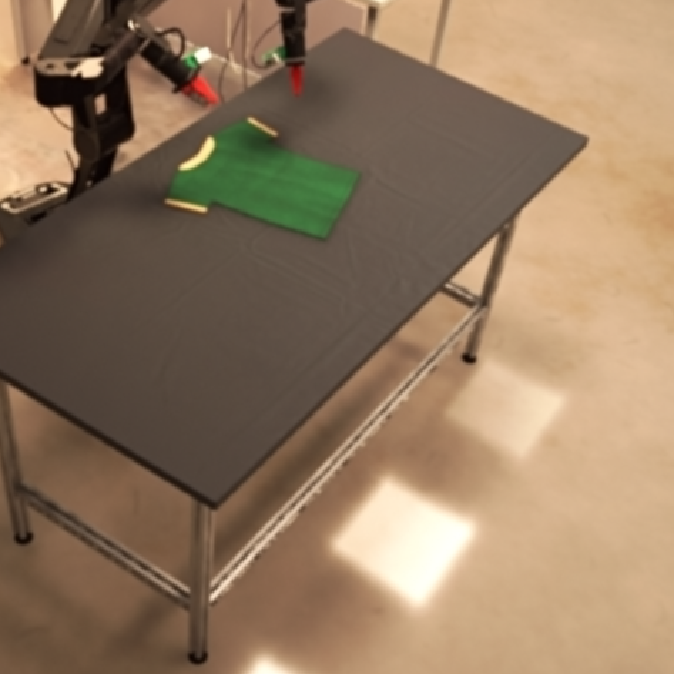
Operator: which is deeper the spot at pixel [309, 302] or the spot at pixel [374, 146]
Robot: spot at pixel [374, 146]
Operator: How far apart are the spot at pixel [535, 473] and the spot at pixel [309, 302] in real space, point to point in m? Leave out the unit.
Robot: 1.26
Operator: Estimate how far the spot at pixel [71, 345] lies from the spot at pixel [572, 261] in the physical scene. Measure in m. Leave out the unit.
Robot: 2.46
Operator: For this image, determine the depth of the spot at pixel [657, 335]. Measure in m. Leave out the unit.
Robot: 3.87
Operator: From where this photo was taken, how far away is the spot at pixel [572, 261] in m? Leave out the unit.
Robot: 4.13
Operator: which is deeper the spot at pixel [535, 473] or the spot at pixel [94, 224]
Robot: spot at pixel [535, 473]
